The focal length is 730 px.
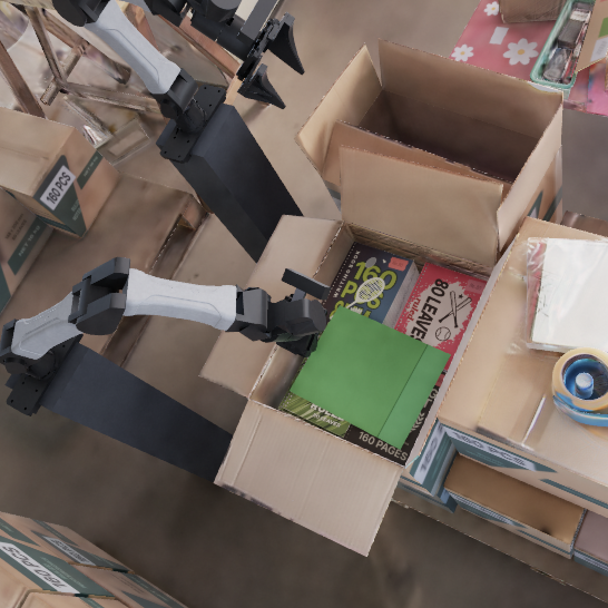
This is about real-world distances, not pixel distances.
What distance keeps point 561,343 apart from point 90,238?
1.774m

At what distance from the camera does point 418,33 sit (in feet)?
8.561

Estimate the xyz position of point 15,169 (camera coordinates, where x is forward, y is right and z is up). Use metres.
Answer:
(2.368, -0.938, 0.436)

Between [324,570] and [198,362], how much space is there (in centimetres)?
76.5

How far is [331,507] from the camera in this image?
4.285 ft

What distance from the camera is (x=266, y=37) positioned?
117.7 cm

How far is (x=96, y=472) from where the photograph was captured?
2.305 metres

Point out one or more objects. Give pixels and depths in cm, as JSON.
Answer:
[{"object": "green folder", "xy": [383, 381], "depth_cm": 141.9}, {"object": "open cardboard box", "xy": [284, 483], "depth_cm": 135.2}, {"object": "stacked carton", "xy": [82, 555], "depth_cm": 184.9}, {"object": "green notebook", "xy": [295, 402], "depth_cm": 146.2}, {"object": "closed cardboard box", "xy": [38, 172], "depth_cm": 232.8}]

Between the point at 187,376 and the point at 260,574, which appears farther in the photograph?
the point at 187,376

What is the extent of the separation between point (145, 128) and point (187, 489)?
1.446 m

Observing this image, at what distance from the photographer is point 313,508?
1319mm

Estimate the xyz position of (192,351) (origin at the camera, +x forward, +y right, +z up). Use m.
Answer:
(2.372, -0.364, -0.154)

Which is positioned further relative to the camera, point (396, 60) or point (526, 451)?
point (396, 60)

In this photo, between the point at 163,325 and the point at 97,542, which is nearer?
the point at 97,542

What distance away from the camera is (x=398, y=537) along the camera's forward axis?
75.89 inches

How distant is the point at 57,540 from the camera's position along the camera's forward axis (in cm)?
186.0

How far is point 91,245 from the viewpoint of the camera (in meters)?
2.513

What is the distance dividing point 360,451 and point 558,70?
839mm
